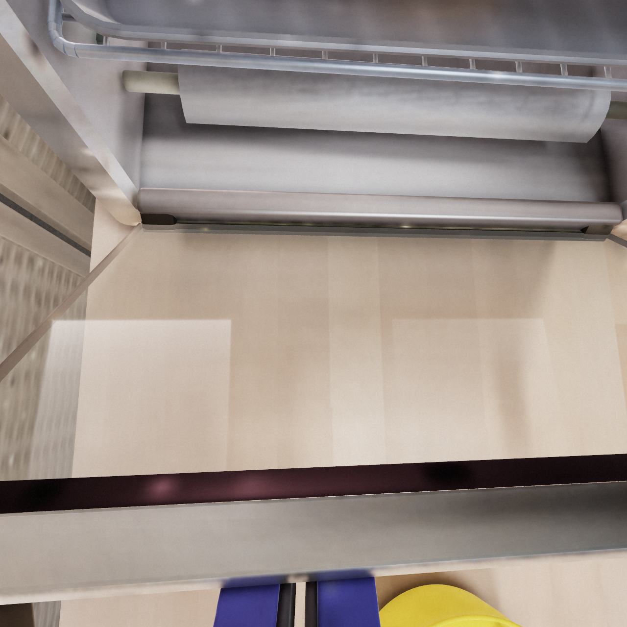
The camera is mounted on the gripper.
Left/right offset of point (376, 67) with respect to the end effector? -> right by 1.0 inches
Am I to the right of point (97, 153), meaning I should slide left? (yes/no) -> yes
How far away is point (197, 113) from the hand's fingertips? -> 7.6 inches
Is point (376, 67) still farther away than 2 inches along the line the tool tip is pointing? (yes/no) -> yes
